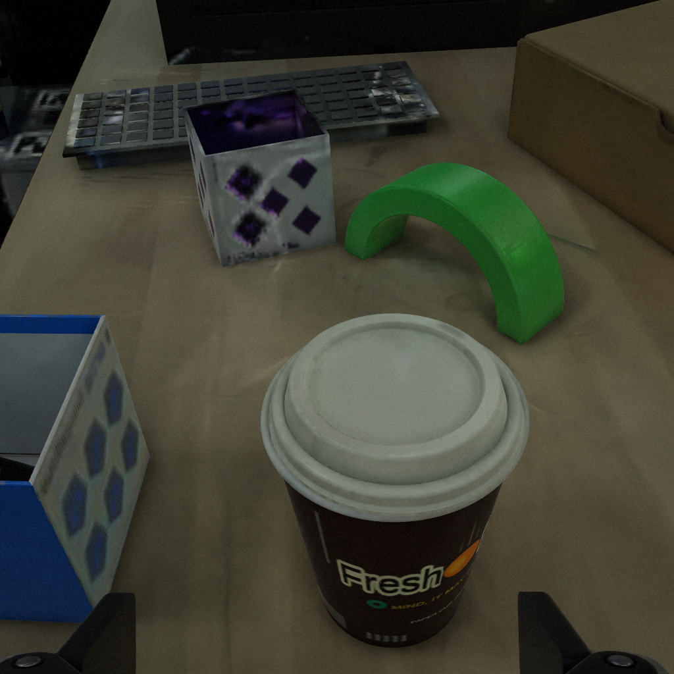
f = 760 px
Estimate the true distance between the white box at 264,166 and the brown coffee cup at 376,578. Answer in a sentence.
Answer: A string stretched from the white box at 264,166 to the brown coffee cup at 376,578 would measure 29.2 centimetres.
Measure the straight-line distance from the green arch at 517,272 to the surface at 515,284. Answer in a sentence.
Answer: Measured in 3D, the distance from the green arch at 517,272 to the surface at 515,284 is 0.6 centimetres.
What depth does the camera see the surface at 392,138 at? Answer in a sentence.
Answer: The surface at 392,138 appears at a camera distance of 63.4 centimetres.
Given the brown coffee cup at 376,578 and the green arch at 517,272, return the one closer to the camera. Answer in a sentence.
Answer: Depth-wise, of the brown coffee cup at 376,578 and the green arch at 517,272, the nearer is the brown coffee cup.
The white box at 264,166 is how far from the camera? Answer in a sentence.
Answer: In this image, the depth of the white box at 264,166 is roughly 47.3 centimetres.
